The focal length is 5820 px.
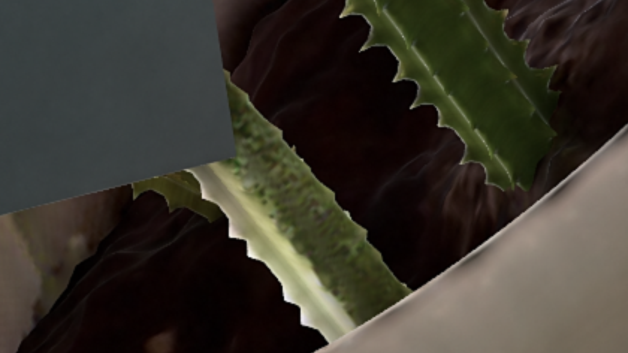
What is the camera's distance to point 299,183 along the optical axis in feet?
1.870

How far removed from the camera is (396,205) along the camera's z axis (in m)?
0.627

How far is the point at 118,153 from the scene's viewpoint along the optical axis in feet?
1.799

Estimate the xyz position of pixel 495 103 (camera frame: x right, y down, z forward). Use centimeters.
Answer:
(1.9, -0.7, 59.6)

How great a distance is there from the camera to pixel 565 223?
1.734 feet

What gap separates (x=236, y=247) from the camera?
63.4 cm

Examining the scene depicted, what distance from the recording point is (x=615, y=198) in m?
0.529

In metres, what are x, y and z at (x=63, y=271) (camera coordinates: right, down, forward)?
(-0.028, 0.011, 0.658)

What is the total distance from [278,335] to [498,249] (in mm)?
99

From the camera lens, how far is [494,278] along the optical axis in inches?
20.84

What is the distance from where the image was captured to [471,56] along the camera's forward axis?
0.592 metres

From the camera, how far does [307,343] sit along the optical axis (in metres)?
0.623

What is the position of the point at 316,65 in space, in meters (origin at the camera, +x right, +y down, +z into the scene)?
(0.000, -0.013, 0.656)
